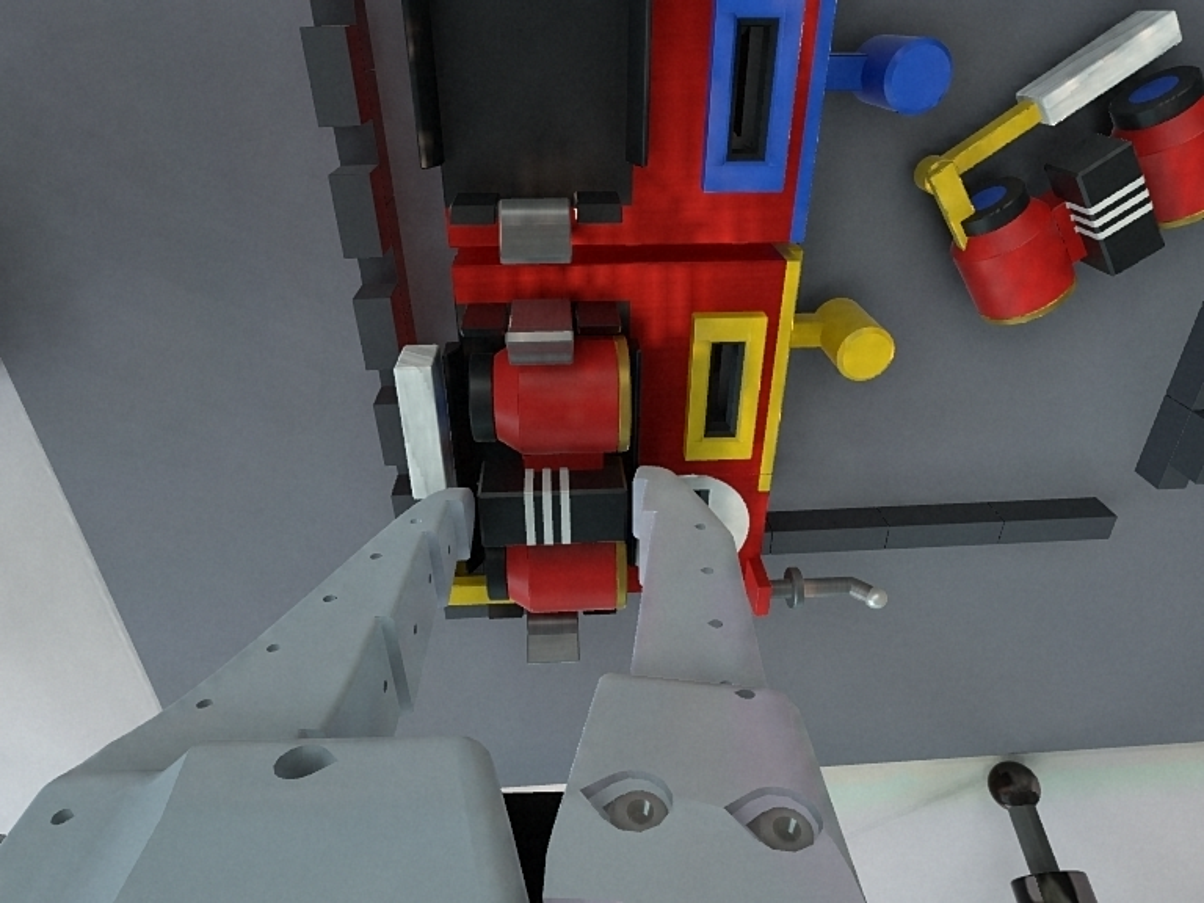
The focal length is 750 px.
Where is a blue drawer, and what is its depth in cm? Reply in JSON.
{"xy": [905, 87], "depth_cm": 13.0}
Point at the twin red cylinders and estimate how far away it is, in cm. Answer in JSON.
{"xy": [1093, 221], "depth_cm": 14.8}
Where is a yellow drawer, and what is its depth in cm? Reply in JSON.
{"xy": [852, 331], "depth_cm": 15.4}
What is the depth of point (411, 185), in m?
0.160
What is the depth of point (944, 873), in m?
0.310
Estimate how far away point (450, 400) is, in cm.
13.3
